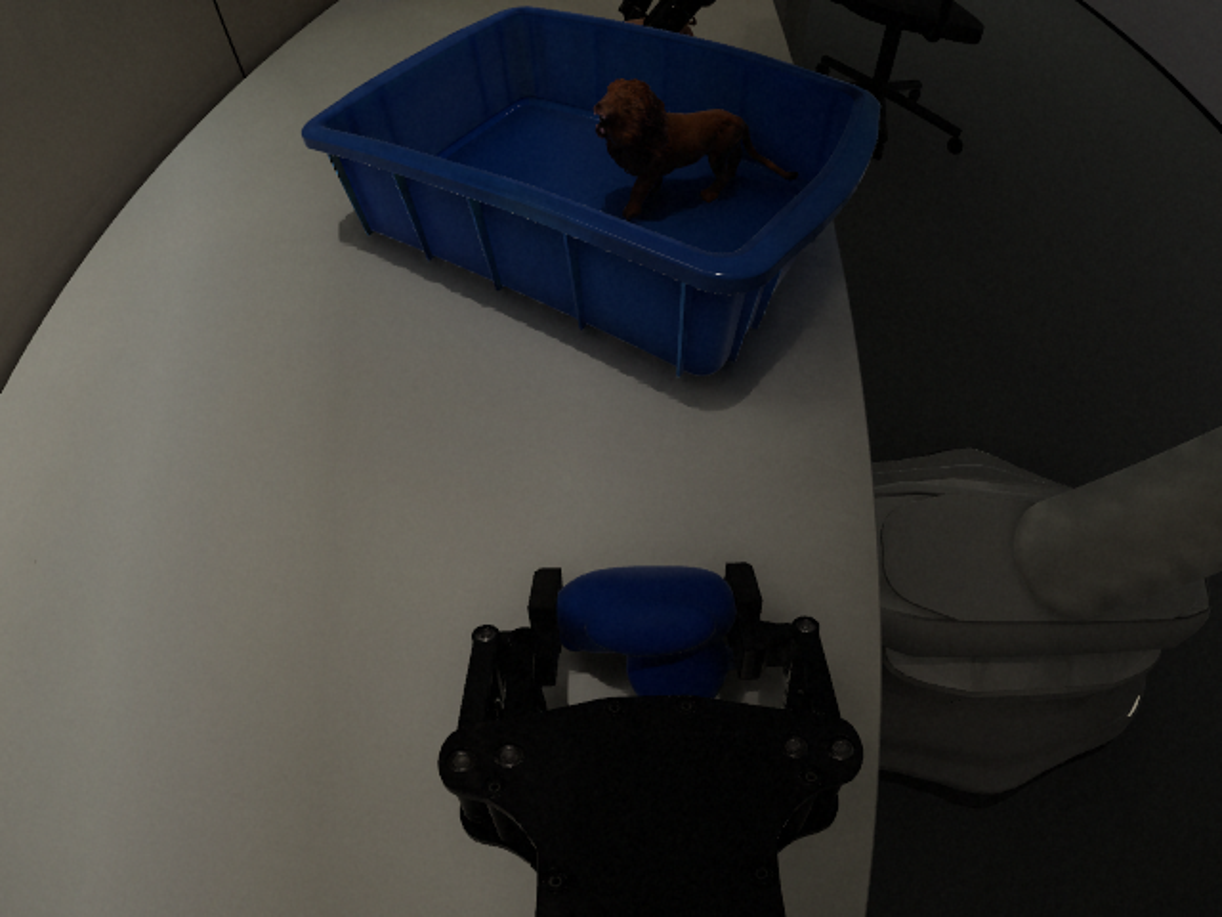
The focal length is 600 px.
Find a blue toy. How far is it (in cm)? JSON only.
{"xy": [663, 646], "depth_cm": 14.4}
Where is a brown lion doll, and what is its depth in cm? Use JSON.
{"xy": [636, 144], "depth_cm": 24.8}
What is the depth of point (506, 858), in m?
0.159
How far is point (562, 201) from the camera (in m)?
0.195
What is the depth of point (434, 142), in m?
0.315
